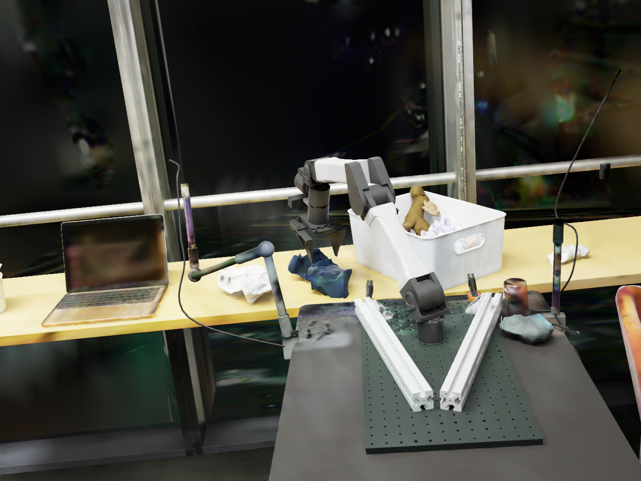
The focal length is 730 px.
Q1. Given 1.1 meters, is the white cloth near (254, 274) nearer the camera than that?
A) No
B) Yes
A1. A

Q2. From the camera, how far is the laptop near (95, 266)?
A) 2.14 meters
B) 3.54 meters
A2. A

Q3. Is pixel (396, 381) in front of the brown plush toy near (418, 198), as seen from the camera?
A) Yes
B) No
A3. A

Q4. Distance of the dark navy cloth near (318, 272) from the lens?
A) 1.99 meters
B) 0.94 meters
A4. A

